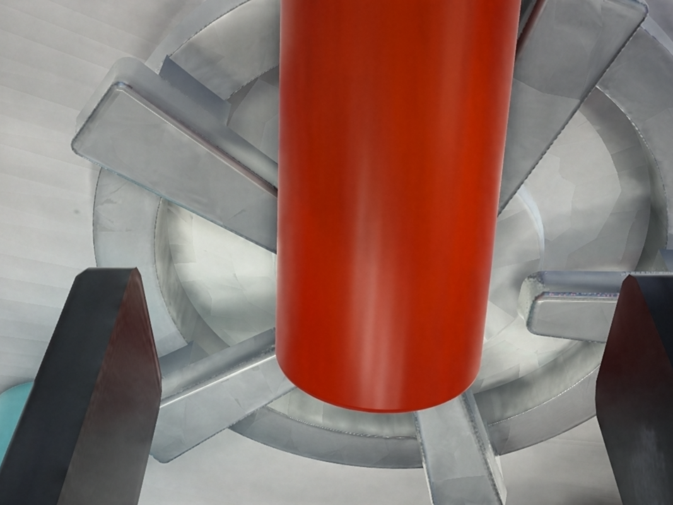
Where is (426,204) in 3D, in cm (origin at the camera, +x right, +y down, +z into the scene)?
(1.3, -0.7, 11.9)

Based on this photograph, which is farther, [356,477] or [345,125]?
[356,477]

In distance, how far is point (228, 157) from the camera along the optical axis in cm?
14.6

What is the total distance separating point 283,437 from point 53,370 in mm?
137

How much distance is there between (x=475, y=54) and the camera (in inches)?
4.44

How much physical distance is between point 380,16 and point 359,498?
16.9 centimetres

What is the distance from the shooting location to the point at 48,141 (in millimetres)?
174

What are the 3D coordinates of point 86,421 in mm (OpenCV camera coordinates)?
(-22, 15, 75)

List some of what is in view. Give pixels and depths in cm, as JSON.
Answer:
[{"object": "orange bottle", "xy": [415, 100], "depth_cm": 11.3}]

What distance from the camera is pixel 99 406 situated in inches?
3.10

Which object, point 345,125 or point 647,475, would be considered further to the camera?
point 345,125

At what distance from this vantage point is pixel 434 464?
0.20 metres

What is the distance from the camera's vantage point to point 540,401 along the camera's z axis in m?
0.20

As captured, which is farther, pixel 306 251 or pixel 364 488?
pixel 364 488

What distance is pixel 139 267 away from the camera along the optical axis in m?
0.18

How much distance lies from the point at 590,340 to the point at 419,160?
0.244 ft

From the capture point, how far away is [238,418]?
0.610 feet
